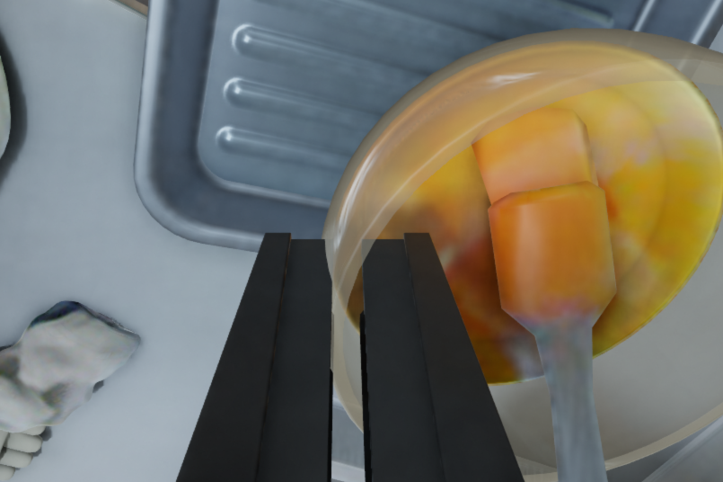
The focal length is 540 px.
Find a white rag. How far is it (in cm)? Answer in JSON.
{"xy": [48, 360], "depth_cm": 35.9}
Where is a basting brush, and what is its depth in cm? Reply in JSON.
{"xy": [546, 211], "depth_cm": 10.3}
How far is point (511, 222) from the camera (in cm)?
10.4
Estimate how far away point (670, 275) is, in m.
0.127
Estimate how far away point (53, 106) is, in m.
0.303
